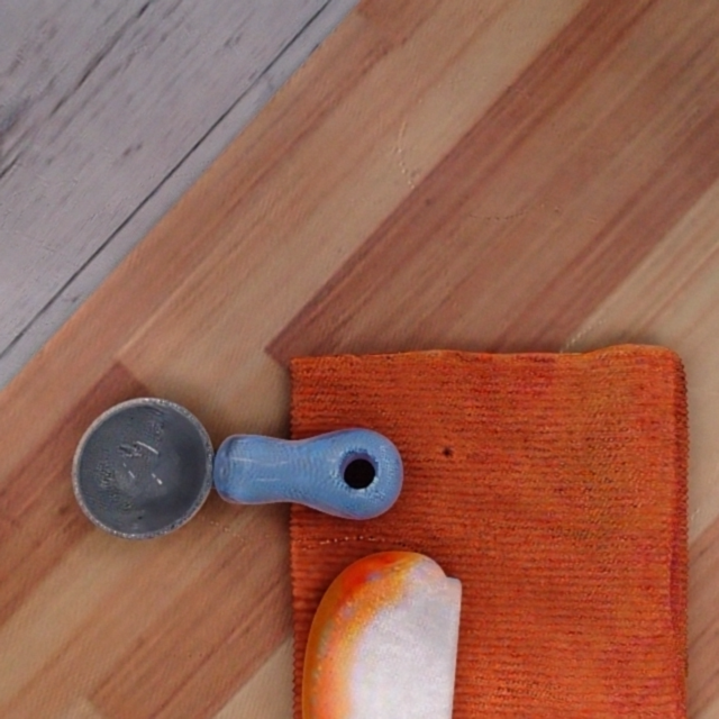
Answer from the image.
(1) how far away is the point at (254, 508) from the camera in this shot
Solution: Somewhere near 21 cm.
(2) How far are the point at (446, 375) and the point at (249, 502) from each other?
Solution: Around 6 cm, point to point.
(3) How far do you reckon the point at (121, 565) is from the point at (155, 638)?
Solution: Approximately 2 cm.
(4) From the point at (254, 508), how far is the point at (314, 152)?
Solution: Close to 10 cm.
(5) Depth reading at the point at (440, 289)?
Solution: The point at (440, 289) sits about 21 cm away.
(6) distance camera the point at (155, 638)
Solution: Depth: 21 cm.
